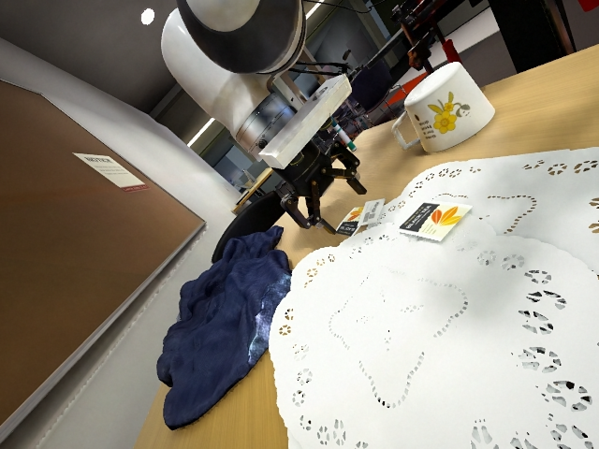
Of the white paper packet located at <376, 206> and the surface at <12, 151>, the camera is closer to the white paper packet located at <376, 206>.
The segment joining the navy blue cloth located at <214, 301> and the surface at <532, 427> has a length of 500 mm.
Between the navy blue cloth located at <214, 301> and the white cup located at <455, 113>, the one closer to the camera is the white cup.
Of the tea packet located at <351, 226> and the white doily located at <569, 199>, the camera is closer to the white doily.
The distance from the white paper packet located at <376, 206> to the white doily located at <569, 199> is 198 mm.
